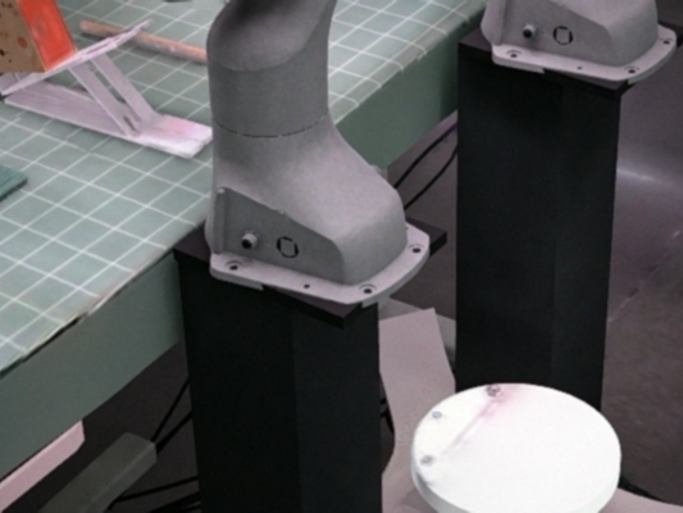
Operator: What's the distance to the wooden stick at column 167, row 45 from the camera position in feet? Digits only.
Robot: 7.0
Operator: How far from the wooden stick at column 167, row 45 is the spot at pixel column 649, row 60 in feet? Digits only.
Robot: 1.8
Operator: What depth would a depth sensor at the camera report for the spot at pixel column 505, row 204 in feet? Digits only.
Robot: 7.3
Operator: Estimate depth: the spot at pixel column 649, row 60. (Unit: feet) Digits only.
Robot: 6.8
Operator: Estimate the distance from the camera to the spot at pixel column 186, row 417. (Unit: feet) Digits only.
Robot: 9.0
